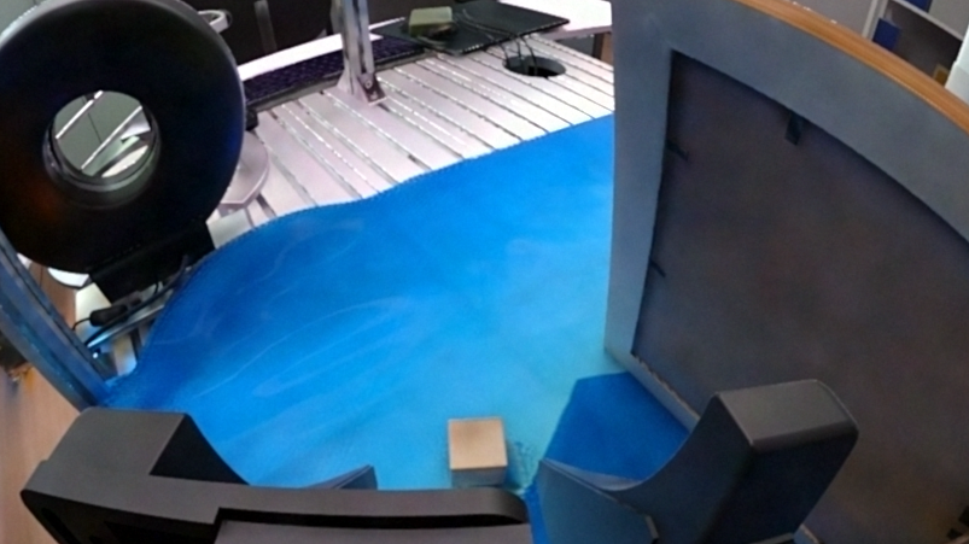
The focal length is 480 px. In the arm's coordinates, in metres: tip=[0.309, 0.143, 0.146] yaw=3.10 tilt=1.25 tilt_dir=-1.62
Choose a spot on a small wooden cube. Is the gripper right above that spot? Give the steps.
Small wooden cube: at (468, 466)
Spot straight below the gripper: (456, 541)
Error right in the image ≈ 0.008 m
Error up in the image ≈ 0.034 m
Image right, in the arm's axes = (cos(yaw), sin(yaw)) = (cos(3.10), sin(3.10)) = (-0.999, 0.042)
Image up, in the arm's axes = (-sin(yaw), cos(yaw)) = (-0.042, -0.999)
Move = error right × image right + error up × image up = 0.008 × (-0.999, 0.042) + 0.034 × (-0.042, -0.999) = (-0.009, -0.034) m
Target = tip + move = (0.309, 0.143) + (-0.009, -0.034) = (0.300, 0.109) m
Length of the move = √((-0.009)² + (-0.034)²) = 0.035 m
Lined up (within 0.02 m)? 0.035 ≥ 0.02, so no
